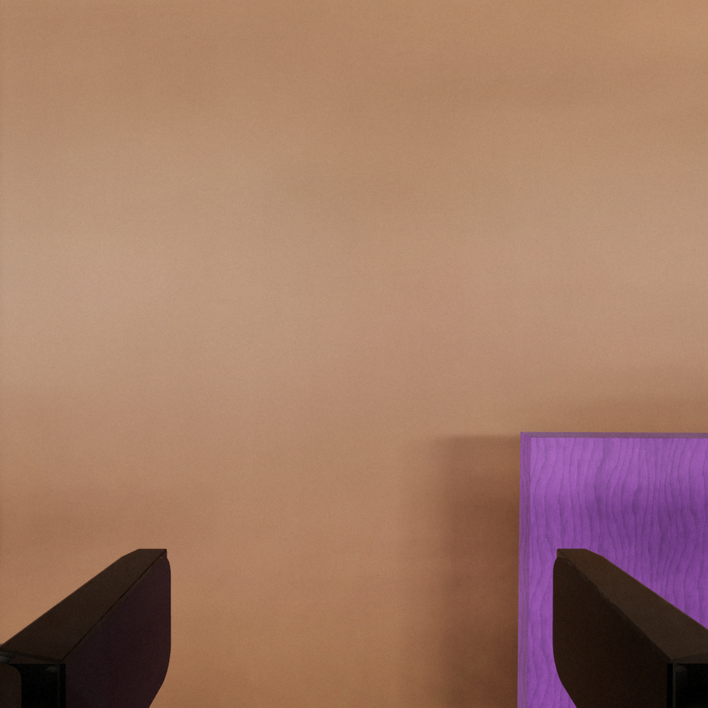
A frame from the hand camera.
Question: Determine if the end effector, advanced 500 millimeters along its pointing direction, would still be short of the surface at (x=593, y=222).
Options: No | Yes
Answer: No

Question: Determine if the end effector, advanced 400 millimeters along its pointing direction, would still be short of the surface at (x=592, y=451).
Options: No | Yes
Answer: No

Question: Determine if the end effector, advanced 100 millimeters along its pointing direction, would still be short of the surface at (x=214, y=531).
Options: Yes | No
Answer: Yes

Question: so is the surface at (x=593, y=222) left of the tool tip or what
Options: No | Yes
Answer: No

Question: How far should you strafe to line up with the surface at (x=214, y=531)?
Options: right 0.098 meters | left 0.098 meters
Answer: left 0.098 meters

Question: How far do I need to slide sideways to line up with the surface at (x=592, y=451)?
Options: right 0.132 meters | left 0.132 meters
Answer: right 0.132 meters

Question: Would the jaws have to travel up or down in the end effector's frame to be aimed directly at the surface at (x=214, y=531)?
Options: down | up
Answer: down

